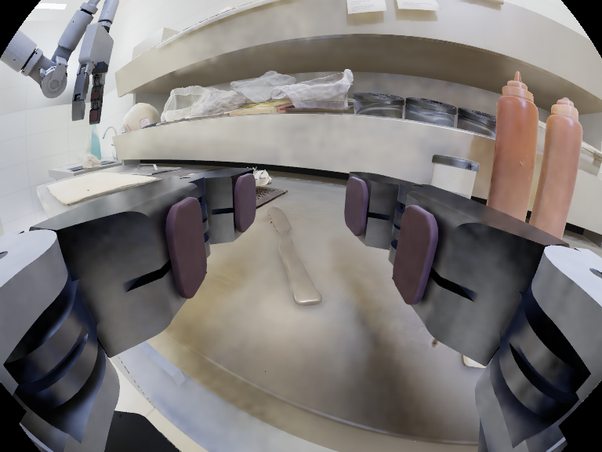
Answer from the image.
<question>Camera distance of the table knife at (303, 287)?</question>
<answer>~14.9cm</answer>
<question>The food tray at (327, 89) and the orange sauce squeeze bottle at (514, 181): which is further from the camera?</question>
<answer>the food tray</answer>
<question>Which sits further from the lens, the cream dough sheet at (66, 189) or the reddish sauce squeeze bottle at (554, 220)?</question>
<answer>the cream dough sheet</answer>
<question>Range to the spot at pixel (397, 64)?</question>
<answer>~54.9cm</answer>
<question>What's the as-the-crow-flies distance from the orange sauce squeeze bottle at (514, 181) to the table knife at (303, 287)?</question>
<answer>~32.3cm</answer>
<question>The spot at pixel (194, 122) vs the spot at pixel (422, 31), which is nearer the lens?</question>
<answer>the spot at pixel (422, 31)</answer>
